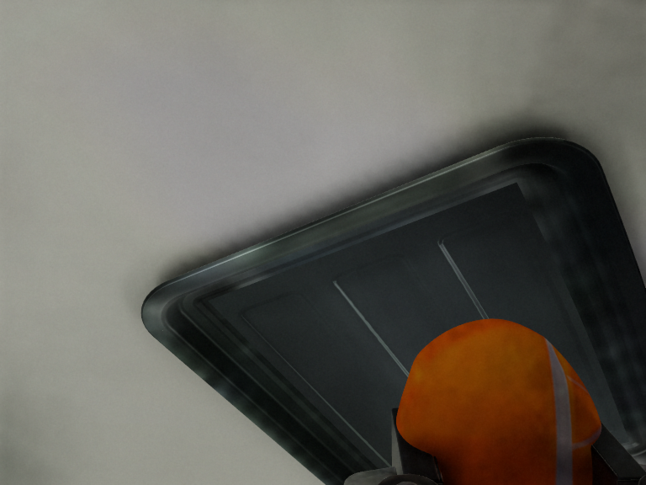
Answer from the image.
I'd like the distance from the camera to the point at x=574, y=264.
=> ~0.242 metres.
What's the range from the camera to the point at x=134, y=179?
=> ~0.219 metres.
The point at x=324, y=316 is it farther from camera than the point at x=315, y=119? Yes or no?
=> Yes.
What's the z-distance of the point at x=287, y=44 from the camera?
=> ~0.185 metres.
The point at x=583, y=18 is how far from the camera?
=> ~0.180 metres.
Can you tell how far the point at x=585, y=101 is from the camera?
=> ~0.198 metres.
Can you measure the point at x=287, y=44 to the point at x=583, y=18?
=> ~0.079 metres.
